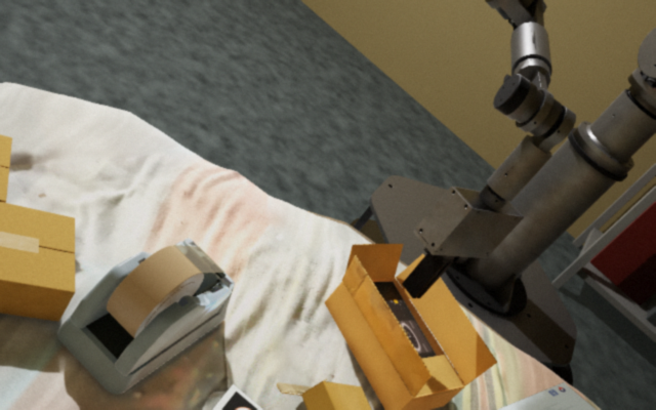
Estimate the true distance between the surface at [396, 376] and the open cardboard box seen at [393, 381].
1.0 cm
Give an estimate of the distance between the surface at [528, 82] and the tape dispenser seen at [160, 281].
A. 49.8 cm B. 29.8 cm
A
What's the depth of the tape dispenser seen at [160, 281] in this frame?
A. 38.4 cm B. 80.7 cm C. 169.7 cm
B
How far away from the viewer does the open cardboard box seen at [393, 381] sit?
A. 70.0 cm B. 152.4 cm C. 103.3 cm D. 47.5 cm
C
